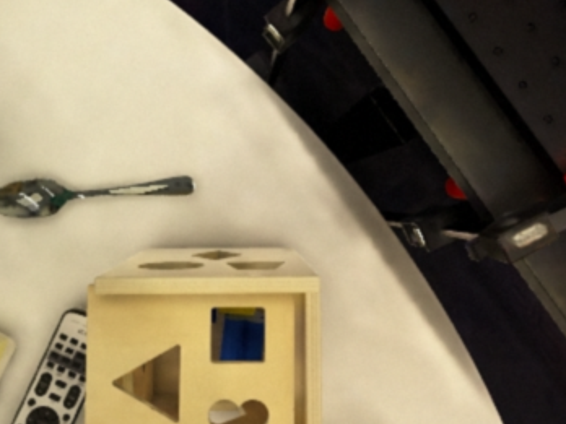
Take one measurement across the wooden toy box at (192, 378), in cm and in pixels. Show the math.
True span ≈ 14.8 cm
Edge pixels: (86, 379), (321, 377)
Span in the image = √((321 − 86)² + (379 − 377)²) = 235 px
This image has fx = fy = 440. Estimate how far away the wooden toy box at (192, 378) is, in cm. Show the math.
Distance from the camera = focal length × true span / span in the image = 440 × 14.8 / 235 = 27.7 cm
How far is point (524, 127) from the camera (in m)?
0.27
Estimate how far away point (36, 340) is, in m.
0.40
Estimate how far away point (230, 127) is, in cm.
41.4
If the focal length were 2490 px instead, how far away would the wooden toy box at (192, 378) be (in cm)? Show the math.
Distance from the camera = focal length × true span / span in the image = 2490 × 14.8 / 235 = 156.8 cm
